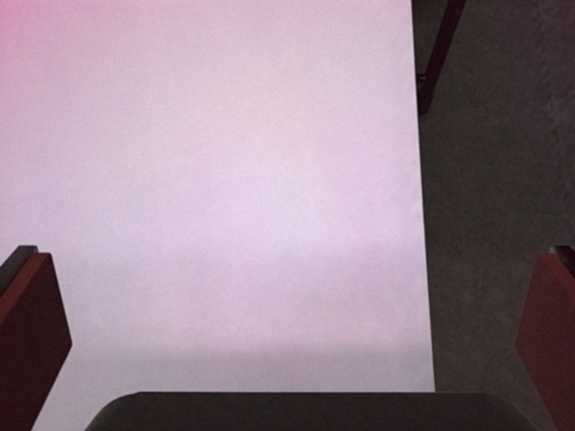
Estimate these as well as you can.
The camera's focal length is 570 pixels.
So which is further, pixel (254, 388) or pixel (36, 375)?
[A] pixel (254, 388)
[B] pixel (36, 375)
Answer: A
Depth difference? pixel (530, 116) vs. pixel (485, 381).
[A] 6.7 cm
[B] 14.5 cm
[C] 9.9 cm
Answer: B
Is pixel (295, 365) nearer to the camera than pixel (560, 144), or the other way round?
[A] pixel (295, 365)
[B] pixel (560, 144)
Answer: A
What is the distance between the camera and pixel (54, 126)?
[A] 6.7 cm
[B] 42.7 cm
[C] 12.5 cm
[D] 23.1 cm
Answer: D
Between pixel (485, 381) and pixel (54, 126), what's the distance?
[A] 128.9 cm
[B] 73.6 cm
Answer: B
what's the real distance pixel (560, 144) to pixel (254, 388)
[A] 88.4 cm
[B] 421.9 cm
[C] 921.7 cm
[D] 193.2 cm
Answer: A
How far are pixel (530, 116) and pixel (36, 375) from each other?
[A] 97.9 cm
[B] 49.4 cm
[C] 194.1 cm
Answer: A
